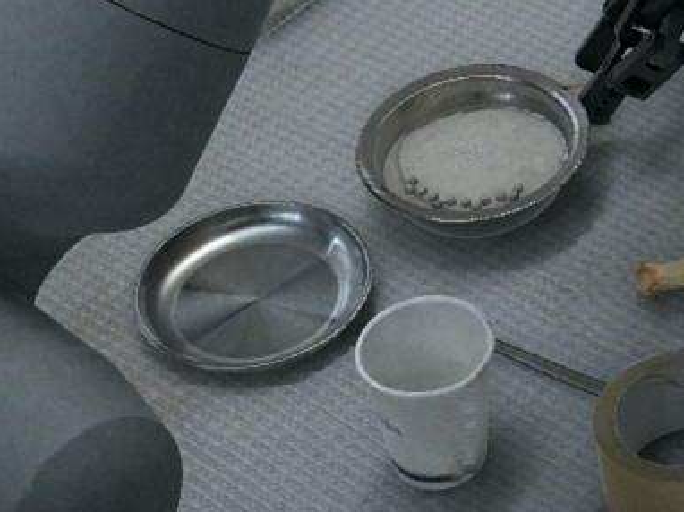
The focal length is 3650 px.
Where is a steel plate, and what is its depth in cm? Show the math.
Position in the image: (239, 314)
Edges: (134, 316), (372, 256)
Size in pixels = sqrt((372 - 134)^2 + (316 - 256)^2) = 245 px
Real size ≈ 14.1 cm
Depth = focal length * real size / size in pixels = 3650 * 14.1 / 245 = 210.1 cm
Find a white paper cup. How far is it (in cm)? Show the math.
Position in the image: (430, 428)
Edges: (425, 295), (425, 488)
Size in pixels = 488 - 295 = 193 px
Real size ≈ 10.5 cm
Depth = focal length * real size / size in pixels = 3650 * 10.5 / 193 = 198.6 cm
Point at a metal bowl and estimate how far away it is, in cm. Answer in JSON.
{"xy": [513, 92], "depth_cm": 217.7}
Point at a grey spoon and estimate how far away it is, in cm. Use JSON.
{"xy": [529, 358], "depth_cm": 203.9}
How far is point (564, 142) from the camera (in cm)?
214.7
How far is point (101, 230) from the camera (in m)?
1.551
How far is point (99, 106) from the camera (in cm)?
151.1
